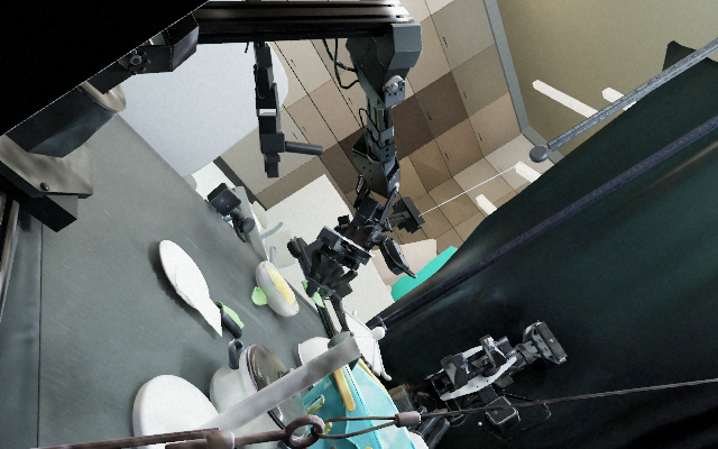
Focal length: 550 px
From the look of it, the spot at pixel (592, 121) is 1387 mm from the camera.
From the look of it, the spot at pixel (615, 372) is 1190 mm from the camera.
From the look of it, the spot at pixel (36, 285) is 453 mm from the camera.
From the look of it, the spot at pixel (576, 437) is 1167 mm from the camera.
